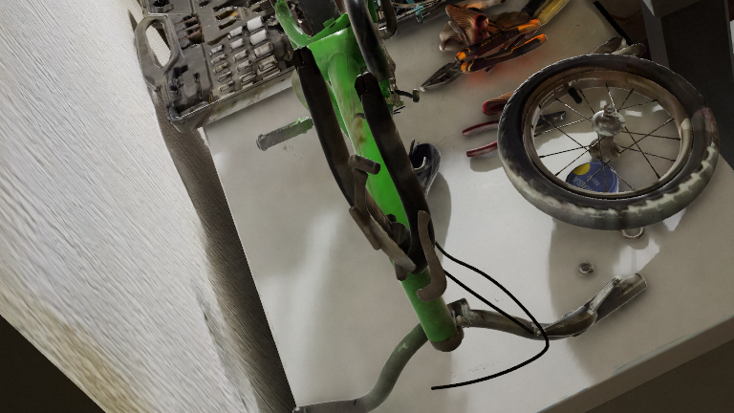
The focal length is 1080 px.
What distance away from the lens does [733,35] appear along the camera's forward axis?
2.239 metres

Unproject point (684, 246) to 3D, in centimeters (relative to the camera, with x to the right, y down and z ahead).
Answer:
(40.9, 5.1, 139.5)

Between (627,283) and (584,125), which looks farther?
(584,125)

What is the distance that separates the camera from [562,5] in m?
1.723

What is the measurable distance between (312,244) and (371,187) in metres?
0.369

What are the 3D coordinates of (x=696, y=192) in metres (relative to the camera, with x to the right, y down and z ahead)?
(0.426, -0.018, 1.402)

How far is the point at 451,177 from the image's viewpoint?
1.598 m

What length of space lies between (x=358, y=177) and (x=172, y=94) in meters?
0.879

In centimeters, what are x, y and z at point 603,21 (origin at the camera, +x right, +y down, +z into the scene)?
(36.8, -28.8, 168.8)

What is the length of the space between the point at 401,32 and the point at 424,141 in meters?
0.249

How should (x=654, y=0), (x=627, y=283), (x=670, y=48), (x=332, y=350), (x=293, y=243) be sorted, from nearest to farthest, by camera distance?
(x=627, y=283)
(x=332, y=350)
(x=293, y=243)
(x=654, y=0)
(x=670, y=48)

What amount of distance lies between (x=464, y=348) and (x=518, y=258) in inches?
5.92

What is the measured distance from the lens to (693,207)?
142.6cm

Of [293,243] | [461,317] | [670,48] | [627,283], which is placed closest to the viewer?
[461,317]

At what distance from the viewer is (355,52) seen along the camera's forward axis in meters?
1.338

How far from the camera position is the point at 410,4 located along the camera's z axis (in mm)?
1774

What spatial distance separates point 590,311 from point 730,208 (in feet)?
0.838

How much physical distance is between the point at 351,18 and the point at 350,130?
133 mm

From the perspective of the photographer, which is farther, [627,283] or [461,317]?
[627,283]

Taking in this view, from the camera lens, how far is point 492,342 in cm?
140.3

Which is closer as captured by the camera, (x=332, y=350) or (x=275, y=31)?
(x=332, y=350)

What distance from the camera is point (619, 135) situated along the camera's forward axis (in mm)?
1541

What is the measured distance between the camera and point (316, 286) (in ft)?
5.111
